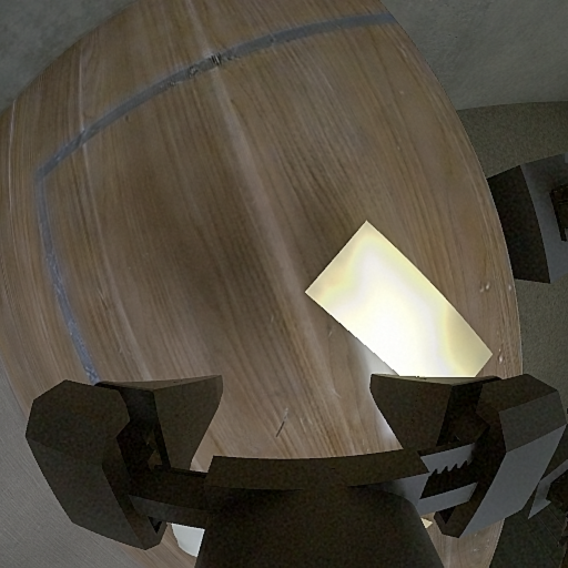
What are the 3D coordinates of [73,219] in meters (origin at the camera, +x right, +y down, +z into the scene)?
(-0.239, -0.074, 0.247)

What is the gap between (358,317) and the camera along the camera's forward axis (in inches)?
9.16

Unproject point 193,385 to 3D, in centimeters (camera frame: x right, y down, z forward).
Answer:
(-3.9, 4.4, 11.0)

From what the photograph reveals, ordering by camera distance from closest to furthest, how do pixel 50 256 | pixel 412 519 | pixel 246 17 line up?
pixel 412 519, pixel 246 17, pixel 50 256

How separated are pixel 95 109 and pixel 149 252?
0.204 meters

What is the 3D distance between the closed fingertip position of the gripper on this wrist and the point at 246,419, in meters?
0.135

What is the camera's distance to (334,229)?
0.229 metres

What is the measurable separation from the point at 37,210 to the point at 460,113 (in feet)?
5.099

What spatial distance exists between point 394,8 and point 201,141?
568 millimetres

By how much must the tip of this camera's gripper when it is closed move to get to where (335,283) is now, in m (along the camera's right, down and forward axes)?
(0.036, -0.057, 0.079)

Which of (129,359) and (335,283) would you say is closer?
(335,283)

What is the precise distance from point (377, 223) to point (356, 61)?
17.3 cm

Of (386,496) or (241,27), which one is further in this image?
(241,27)

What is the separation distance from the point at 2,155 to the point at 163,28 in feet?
1.084

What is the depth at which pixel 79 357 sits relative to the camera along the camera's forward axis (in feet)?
0.863

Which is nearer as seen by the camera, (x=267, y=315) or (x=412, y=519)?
(x=412, y=519)

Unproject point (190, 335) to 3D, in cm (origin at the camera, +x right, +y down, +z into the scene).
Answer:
(-8.8, 4.8, 24.8)

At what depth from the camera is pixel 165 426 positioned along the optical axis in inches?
3.34

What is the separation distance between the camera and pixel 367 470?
0.049 metres

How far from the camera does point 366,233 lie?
22.6 centimetres

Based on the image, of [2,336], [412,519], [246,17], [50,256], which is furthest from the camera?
[2,336]

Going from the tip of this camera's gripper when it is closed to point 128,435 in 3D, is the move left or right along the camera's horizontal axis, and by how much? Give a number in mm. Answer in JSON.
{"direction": "left", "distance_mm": 61}

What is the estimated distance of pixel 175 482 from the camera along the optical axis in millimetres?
67

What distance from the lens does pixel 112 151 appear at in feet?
0.777

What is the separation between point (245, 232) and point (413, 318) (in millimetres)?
167

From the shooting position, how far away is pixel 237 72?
0.722 feet

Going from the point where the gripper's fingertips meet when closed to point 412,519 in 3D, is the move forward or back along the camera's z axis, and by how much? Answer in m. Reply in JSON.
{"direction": "back", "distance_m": 0.114}
